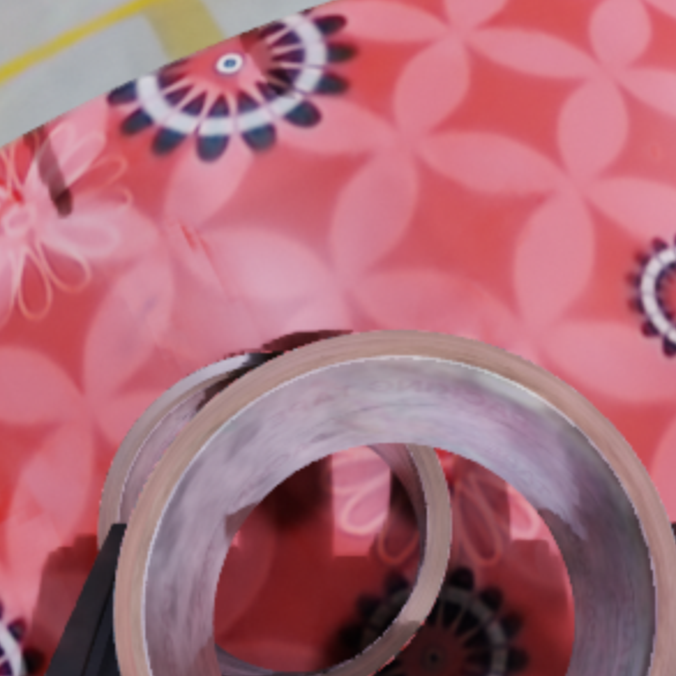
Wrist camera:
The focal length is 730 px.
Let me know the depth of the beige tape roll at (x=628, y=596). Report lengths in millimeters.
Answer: It's about 106 mm away.
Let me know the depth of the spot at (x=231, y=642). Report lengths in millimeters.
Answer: It's about 201 mm away.
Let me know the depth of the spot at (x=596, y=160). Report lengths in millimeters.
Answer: It's about 260 mm away.
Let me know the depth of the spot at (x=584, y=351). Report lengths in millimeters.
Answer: It's about 230 mm away.
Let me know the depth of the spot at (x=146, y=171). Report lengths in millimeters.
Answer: It's about 271 mm away.
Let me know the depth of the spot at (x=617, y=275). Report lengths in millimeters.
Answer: It's about 240 mm away.
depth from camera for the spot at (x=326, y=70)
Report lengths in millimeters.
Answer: About 285 mm.
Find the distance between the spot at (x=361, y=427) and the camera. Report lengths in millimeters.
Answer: It's about 144 mm away.
